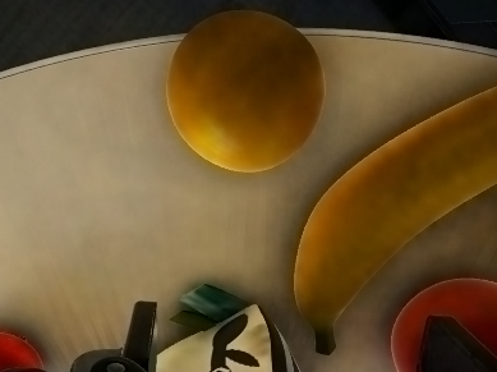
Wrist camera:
How wide must the gripper open to fit around the yellow orange fruit at pixel <259, 106>, in inches? Just the number.
2.3
For this image, determine the depth of the yellow orange fruit at pixel <259, 106>. Measure in inches. Just the number.
7.1
How far is the yellow orange fruit at pixel <259, 106> located from the yellow banana at pixel <408, 164>, in inches? Just the number.
2.9
Please tell me the depth of the yellow banana at pixel <408, 164> as seen from the camera. Measure in inches. Just the number.
8.4
